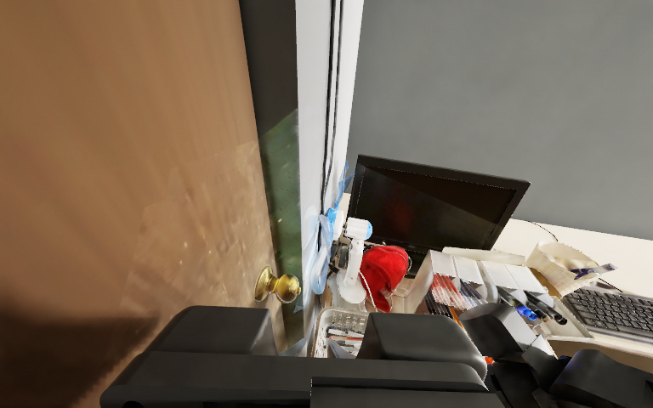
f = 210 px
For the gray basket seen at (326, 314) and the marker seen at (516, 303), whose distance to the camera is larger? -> The gray basket.
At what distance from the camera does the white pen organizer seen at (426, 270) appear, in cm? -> Roughly 46.6 cm from the viewpoint.
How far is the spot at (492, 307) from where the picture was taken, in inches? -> Depth: 11.3 in.
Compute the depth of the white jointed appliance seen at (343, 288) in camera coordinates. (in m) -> About 0.523 m.
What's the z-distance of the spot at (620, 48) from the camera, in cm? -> Somewhere near 58.2 cm.
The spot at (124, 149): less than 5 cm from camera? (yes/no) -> no
